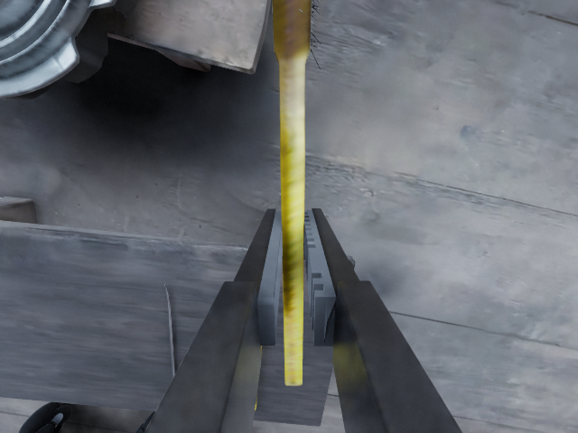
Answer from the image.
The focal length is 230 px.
Input: Distance of pixel (511, 48) from the lens? Report lengths in cm.
Output: Roughly 23.8 cm from the viewpoint.
Input: Estimate the camera's range to the yellow brush near (293, 177). Report lengths in cm.
Output: Roughly 7.2 cm from the viewpoint.
Input: So is pixel (107, 200) further from the camera than 16 cm, would you say?
Output: Yes.
Input: What's the range from the camera to pixel (62, 151)? Report lengths in cm.
Output: It's about 28.0 cm away.
Input: i need the depth for pixel (92, 345)
Report lengths in cm.
Output: 26.0 cm or so.
Input: is pixel (499, 72) nearer to camera compared to pixel (535, 405)
Output: Yes.
Input: depth from camera for pixel (480, 330)
Report lengths in cm.
Output: Close to 35.2 cm.
